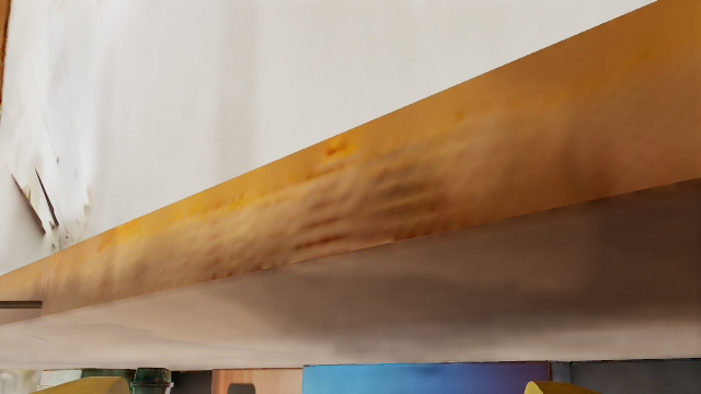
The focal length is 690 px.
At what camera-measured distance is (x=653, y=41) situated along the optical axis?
62 millimetres

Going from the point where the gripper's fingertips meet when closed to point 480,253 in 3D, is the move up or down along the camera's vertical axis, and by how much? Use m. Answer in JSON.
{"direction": "up", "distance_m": 0.023}

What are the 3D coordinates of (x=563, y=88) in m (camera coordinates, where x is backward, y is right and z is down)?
(-0.068, 0.021, -0.011)

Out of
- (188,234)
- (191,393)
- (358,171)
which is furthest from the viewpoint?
(191,393)

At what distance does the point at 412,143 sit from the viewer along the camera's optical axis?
84 millimetres

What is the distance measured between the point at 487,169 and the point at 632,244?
18 millimetres

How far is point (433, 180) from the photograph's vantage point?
8.0cm

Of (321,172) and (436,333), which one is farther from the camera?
(436,333)

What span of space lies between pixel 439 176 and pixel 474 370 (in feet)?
0.757

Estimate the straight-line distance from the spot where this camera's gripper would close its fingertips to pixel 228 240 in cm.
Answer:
3.4

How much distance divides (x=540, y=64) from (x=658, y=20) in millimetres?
13

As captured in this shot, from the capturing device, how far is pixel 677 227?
2.66 inches

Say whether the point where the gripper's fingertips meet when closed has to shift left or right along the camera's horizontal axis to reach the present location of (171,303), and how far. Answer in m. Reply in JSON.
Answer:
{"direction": "left", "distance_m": 0.034}

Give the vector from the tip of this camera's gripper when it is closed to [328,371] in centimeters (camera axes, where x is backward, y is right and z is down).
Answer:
(-27.0, -0.9, 6.3)

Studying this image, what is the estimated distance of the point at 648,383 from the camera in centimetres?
24.2

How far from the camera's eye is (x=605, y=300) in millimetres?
95

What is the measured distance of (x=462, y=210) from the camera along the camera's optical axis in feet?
0.249

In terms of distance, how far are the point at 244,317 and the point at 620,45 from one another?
0.106 m

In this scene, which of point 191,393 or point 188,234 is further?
point 191,393

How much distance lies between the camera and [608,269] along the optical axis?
0.084 m

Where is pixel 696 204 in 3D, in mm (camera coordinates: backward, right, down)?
(-60, 30, 1)

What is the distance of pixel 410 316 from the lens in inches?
4.84

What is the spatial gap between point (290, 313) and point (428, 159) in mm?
66

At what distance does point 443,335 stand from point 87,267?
0.286ft

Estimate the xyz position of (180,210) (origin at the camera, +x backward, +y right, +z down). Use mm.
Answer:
(-132, -33, 3)

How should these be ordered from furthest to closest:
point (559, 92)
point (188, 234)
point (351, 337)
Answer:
point (351, 337)
point (188, 234)
point (559, 92)

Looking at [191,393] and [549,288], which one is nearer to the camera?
[549,288]
